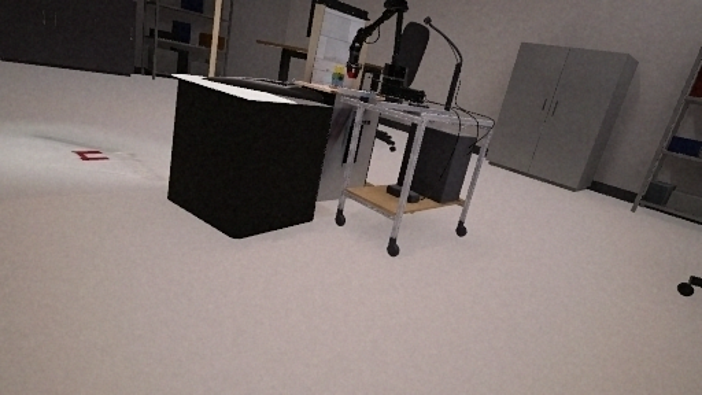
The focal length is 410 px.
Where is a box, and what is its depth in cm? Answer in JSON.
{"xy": [276, 169], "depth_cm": 146.4}
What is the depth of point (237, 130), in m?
1.337
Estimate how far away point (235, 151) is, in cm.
135.9
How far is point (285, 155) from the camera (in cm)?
147.8
